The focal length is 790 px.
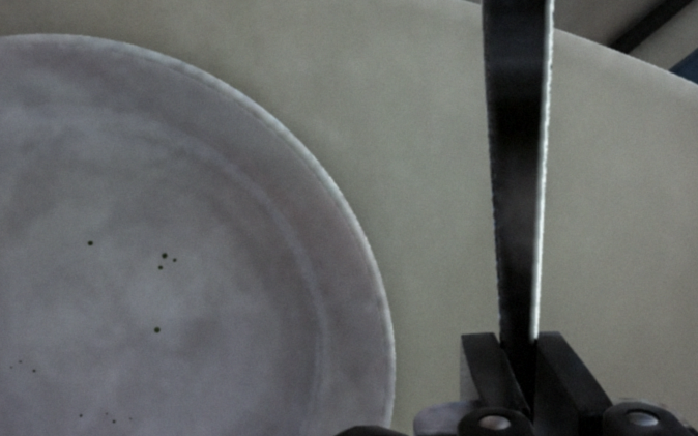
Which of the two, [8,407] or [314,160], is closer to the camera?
[314,160]

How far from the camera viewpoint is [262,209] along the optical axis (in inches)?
9.56

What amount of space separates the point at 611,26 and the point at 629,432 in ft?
3.205

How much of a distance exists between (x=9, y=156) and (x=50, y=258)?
0.035m

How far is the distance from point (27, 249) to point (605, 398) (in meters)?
0.190

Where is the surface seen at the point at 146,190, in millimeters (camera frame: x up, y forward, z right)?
(9, 249, -64)

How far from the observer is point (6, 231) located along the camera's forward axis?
9.92 inches

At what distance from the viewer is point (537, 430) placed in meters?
0.157

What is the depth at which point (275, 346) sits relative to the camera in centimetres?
25.4

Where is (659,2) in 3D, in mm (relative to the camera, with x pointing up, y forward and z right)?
(276, 1001, 397)

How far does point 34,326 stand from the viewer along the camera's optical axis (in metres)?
0.259

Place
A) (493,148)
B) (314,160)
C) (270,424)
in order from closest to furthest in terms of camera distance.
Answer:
(493,148) → (314,160) → (270,424)

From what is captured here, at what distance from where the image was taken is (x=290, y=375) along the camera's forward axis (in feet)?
0.829

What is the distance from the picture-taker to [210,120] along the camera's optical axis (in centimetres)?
22.6

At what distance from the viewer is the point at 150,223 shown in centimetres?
25.2

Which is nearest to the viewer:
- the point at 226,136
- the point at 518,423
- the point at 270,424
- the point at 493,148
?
the point at 518,423

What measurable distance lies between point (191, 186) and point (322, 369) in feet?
0.230

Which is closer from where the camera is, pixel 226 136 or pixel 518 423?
pixel 518 423

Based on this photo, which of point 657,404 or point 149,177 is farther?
point 149,177

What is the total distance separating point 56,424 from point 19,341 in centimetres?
3.0

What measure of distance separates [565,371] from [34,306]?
181 mm

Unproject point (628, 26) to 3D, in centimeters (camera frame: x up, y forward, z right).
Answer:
(24.6, 100.6, 35.9)

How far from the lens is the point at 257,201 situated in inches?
9.54
